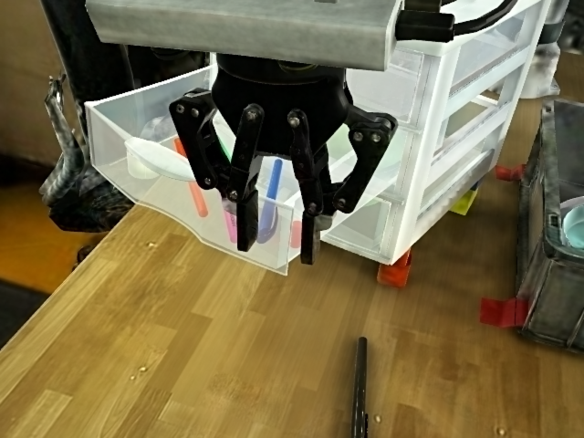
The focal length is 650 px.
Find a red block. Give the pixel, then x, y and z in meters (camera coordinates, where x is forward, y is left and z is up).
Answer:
[390,278], at (0.745, -0.113, -0.069)

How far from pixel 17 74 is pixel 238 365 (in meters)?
1.77

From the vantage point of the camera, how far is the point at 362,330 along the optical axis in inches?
27.14

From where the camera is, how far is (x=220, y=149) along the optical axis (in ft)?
1.39

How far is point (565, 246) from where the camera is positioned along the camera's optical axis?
2.078 feet

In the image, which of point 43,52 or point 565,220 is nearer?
point 565,220

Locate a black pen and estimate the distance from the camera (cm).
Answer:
(361, 381), 61.7 cm

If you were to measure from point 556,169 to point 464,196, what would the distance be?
14.0 cm

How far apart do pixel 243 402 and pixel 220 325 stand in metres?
0.10

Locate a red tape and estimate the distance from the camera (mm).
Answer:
(493, 309), 736 mm

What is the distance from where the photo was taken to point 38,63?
203.2cm

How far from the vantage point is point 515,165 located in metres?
1.02

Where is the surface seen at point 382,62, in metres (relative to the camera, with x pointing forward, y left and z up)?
(0.258, -0.036, 0.062)

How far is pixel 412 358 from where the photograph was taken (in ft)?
2.18

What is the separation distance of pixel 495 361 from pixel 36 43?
179.3 cm

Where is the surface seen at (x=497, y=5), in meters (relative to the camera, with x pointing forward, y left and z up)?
(0.649, -0.206, 0.215)

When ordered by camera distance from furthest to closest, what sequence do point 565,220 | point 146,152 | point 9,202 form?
1. point 9,202
2. point 565,220
3. point 146,152

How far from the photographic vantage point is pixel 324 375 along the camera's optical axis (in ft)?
2.08

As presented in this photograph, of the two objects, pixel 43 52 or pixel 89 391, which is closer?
pixel 89 391

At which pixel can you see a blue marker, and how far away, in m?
[272,191], 0.615 m

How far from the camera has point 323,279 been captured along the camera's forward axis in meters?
0.75
